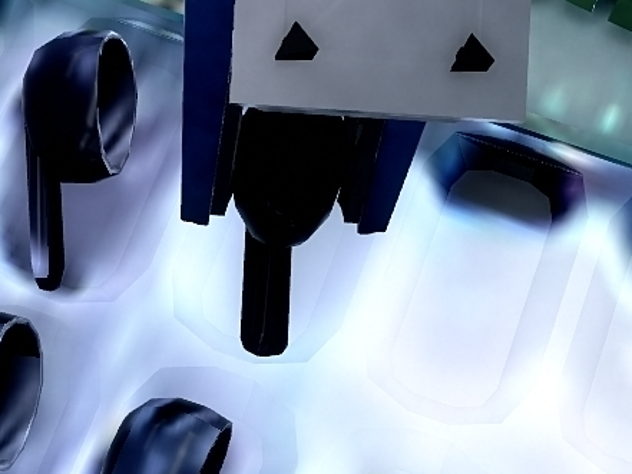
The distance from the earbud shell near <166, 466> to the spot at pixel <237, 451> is 1.9 cm.
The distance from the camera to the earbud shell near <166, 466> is 30.5 cm.
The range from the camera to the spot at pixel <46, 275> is 32.6 cm.
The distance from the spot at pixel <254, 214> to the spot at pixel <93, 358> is 2.8 cm.
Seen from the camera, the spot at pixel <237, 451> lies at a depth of 32.3 cm.
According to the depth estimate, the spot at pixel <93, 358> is 32.4 cm from the camera.
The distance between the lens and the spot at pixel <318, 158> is 34.0 cm.
